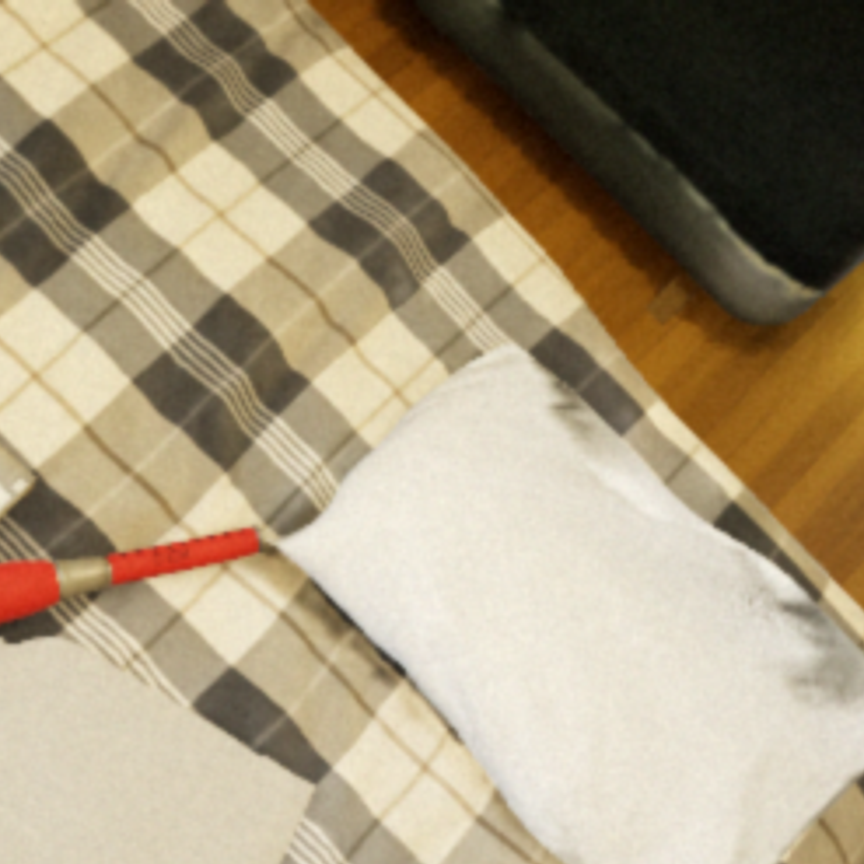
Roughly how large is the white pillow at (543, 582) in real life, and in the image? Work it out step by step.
True size ≈ 62.4 cm
Edges: (395, 427), (793, 844)
Apparent size = sqrt((793 - 395)^2 + (844 - 427)^2) = 576 px
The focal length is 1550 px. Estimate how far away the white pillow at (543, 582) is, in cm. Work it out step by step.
Depth = focal length * true size / apparent size = 1550 * 62.4 / 576 = 167.9 cm
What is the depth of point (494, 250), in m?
1.956
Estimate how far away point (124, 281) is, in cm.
179.9
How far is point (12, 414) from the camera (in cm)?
172.3
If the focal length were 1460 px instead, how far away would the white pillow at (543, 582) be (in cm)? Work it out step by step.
Depth = focal length * true size / apparent size = 1460 * 62.4 / 576 = 158.2 cm
